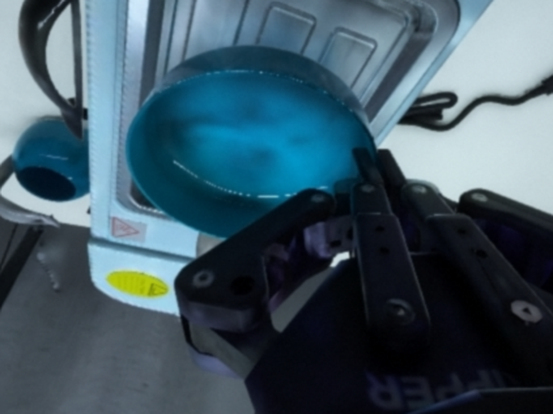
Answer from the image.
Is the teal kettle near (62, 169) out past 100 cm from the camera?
no
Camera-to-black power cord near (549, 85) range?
around 38.6 cm
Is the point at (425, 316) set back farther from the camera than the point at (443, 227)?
no
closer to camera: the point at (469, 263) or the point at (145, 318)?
the point at (469, 263)
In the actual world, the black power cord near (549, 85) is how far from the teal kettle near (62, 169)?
around 60.4 cm
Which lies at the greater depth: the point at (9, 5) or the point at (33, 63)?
the point at (9, 5)
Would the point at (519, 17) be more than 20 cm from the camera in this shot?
yes
